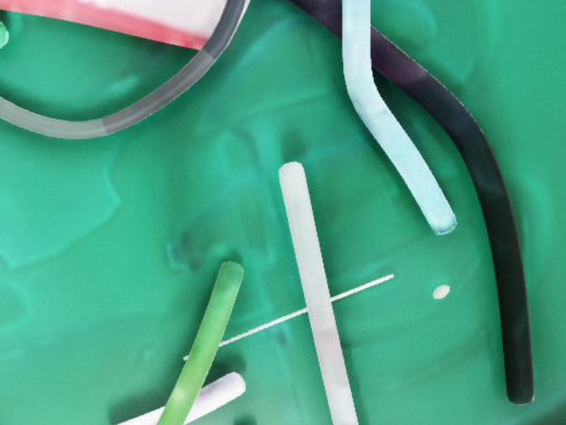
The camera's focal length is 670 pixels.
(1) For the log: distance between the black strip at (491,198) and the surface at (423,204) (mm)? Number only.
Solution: 19
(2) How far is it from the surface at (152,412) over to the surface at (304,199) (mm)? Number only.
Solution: 79
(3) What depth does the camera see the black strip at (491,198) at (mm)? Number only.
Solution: 200
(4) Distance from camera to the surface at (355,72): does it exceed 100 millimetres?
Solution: yes
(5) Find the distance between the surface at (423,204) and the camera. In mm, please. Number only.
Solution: 199
